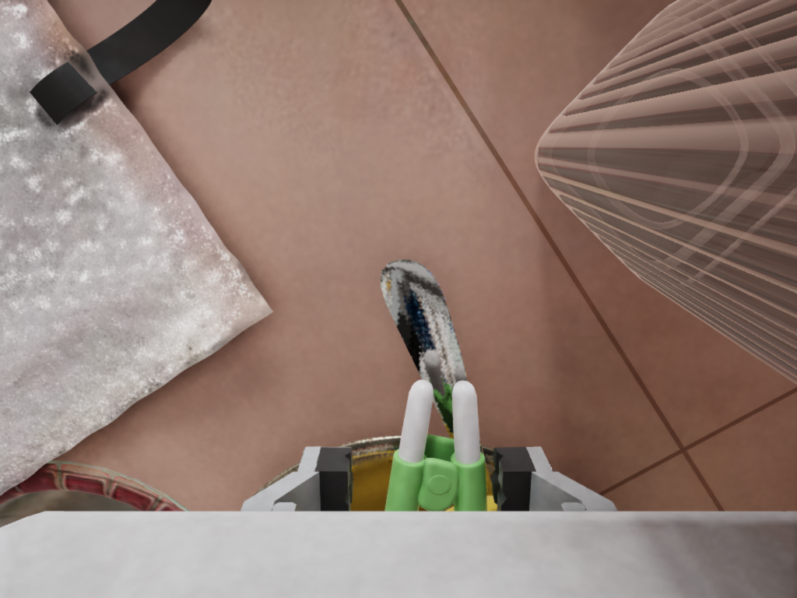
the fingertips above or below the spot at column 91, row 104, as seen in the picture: below
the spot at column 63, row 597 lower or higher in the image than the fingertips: lower
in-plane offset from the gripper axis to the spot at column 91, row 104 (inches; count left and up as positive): 4.5, 4.4
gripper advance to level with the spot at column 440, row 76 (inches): 1.8
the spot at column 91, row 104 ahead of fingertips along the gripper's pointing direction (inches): 1.8
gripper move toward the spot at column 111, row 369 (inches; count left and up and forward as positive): 4.7, 0.6, 1.8
